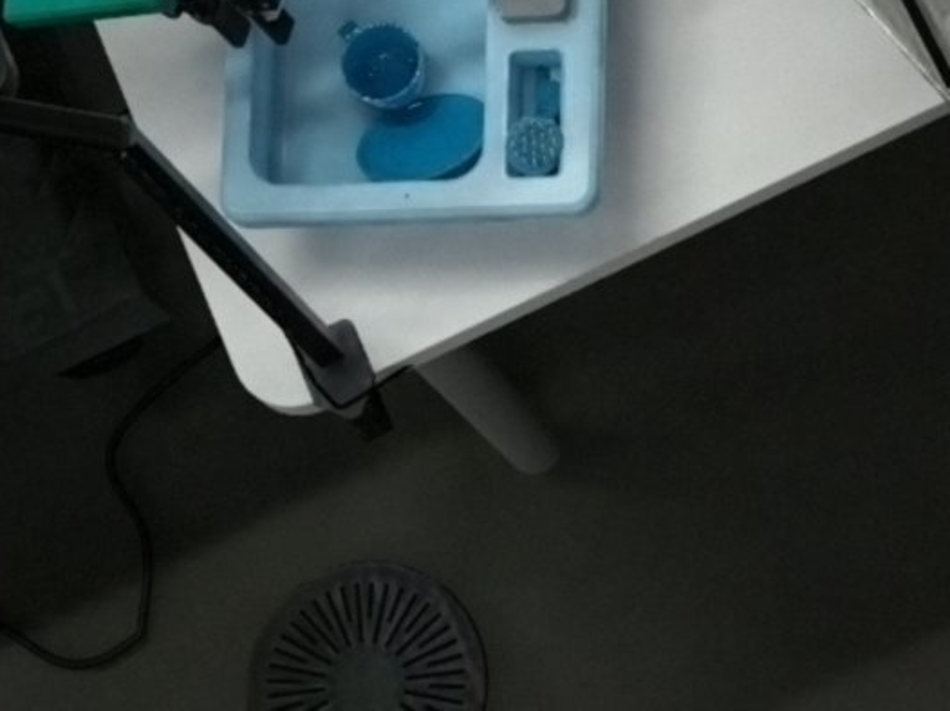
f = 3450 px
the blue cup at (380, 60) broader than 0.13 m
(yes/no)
no
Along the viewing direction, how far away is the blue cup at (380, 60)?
2.47 m
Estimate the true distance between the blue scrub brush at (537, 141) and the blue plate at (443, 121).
0.10 m
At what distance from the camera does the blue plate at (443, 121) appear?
2.43 m
